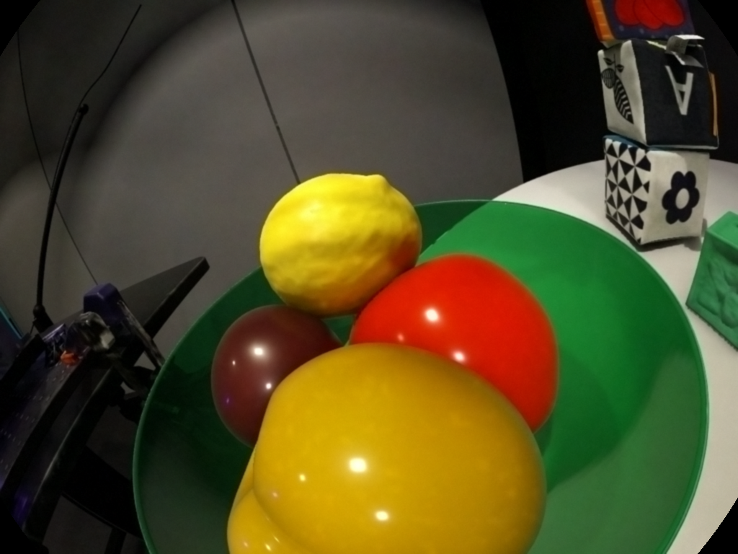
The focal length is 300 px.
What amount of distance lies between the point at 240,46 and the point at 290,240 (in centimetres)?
119.6

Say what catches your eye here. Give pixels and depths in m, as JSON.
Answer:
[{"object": "yellow lemon", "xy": [318, 259], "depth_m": 0.086}]

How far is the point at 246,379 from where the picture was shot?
0.072 meters

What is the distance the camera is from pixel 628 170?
0.159 meters

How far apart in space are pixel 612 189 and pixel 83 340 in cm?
45.6

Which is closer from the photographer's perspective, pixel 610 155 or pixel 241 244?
pixel 610 155

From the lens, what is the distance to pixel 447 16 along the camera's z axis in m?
0.846

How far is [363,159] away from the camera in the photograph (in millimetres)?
1089

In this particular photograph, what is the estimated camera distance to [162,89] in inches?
31.42

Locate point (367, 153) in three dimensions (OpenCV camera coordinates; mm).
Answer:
(-7, -479, 1081)

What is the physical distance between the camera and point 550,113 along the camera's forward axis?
1.000 m

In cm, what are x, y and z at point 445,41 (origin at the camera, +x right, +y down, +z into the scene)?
(30.6, -94.6, 90.0)

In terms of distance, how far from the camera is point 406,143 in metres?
1.086

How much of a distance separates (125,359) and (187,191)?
1068 millimetres

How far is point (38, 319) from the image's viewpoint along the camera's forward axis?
0.396 metres

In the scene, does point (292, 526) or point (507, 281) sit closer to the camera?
point (292, 526)

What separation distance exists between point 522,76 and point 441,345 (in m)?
1.474

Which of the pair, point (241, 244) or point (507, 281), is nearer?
point (507, 281)
